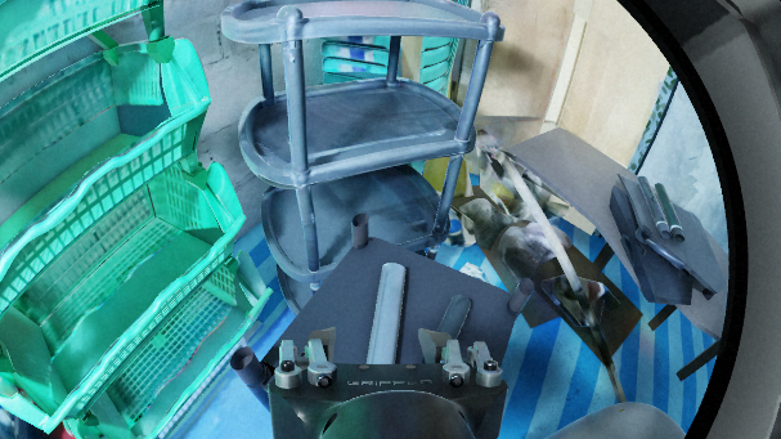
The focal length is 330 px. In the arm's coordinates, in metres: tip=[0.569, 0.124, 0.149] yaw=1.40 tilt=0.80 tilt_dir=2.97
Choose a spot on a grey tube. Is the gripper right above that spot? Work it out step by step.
Grey tube: at (386, 341)
Going straight down, the gripper lands at: (370, 392)
Offset right in the picture ≈ 0.019 m
Offset up in the picture ≈ 0.062 m
Picture right, in the arm's axes = (cos(yaw), sin(yaw)) = (cos(1.40), sin(1.40)) = (0.170, 0.985)
Picture up, in the arm's axes = (-sin(yaw), cos(yaw)) = (-0.985, 0.170)
Move = offset right · picture right + offset up · picture up = 0.019 · (0.170, 0.985) + 0.062 · (-0.985, 0.170) = (-0.058, 0.029) m
Goal = tip + move = (0.569, 0.124) + (-0.058, 0.029) = (0.511, 0.153) m
Length of the move = √((-0.058)² + 0.029²) = 0.065 m
Lined up (within 0.02 m)? 0.065 ≥ 0.02, so no
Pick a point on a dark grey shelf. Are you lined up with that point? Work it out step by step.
Dark grey shelf: at (283, 142)
Going straight down, the gripper lands at: (370, 392)
Offset right in the picture ≈ -0.156 m
Offset up in the picture ≈ 0.401 m
Picture right, in the arm's axes = (cos(yaw), sin(yaw)) = (cos(1.40), sin(1.40)) = (0.170, 0.985)
Picture up, in the arm's axes = (-sin(yaw), cos(yaw)) = (-0.985, 0.170)
Move = offset right · picture right + offset up · picture up = -0.156 · (0.170, 0.985) + 0.401 · (-0.985, 0.170) = (-0.422, -0.085) m
Goal = tip + move = (0.569, 0.124) + (-0.422, -0.085) = (0.147, 0.039) m
Length of the move = √((-0.422)² + (-0.085)²) = 0.430 m
Lined up (within 0.02 m)? 0.430 ≥ 0.02, so no
